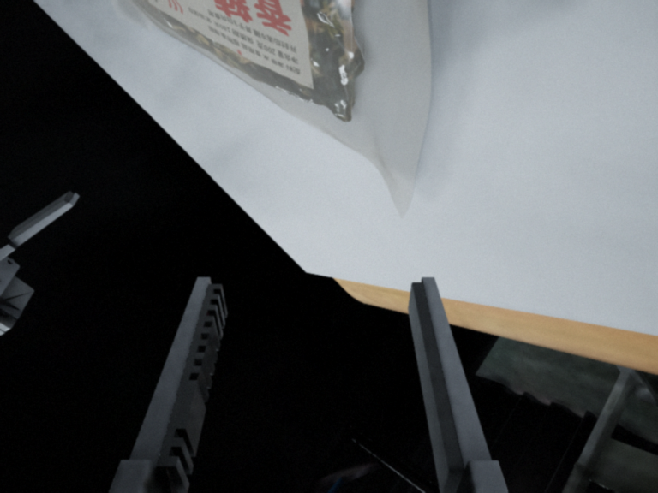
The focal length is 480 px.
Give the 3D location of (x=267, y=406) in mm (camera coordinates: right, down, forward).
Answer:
(-217, 568, 1682)

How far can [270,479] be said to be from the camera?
1.647 metres

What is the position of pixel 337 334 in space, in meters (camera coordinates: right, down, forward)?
(0.034, 0.329, 1.781)

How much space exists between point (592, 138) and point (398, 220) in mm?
156

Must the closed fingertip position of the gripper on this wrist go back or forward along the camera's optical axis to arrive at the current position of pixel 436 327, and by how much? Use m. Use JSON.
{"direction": "back", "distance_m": 0.018}

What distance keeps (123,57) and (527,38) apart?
365mm

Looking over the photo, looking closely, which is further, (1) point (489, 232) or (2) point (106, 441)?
(2) point (106, 441)

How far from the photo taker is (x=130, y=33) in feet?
1.189

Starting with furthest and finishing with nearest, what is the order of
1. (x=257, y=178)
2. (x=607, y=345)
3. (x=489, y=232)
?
1. (x=257, y=178)
2. (x=607, y=345)
3. (x=489, y=232)

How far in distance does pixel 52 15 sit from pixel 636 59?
0.492 m

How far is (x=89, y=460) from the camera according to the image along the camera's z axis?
4.670ft

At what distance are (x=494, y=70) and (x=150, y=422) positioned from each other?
0.527 feet

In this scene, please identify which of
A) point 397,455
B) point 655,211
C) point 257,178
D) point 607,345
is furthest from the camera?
point 397,455

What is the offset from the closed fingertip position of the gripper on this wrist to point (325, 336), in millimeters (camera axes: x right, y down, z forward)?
(-11, 320, 1621)

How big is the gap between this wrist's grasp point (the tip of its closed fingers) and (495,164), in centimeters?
12.0

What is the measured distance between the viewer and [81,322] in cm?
136.7

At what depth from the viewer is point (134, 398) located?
1.467 meters

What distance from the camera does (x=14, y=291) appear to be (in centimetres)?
36.7

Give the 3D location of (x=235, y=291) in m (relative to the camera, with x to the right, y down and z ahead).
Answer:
(-0.312, 0.150, 1.584)

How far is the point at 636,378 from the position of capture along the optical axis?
5.072 feet

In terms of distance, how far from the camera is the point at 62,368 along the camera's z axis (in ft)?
4.407

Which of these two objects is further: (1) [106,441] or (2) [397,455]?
(1) [106,441]

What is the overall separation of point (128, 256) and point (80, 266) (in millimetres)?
129

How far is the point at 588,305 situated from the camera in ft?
0.832

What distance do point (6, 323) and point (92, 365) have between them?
3.820 feet

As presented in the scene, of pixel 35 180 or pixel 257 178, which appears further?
pixel 35 180

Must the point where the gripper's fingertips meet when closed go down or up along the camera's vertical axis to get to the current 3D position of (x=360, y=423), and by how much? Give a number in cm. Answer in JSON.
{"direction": "down", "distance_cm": 50.4}
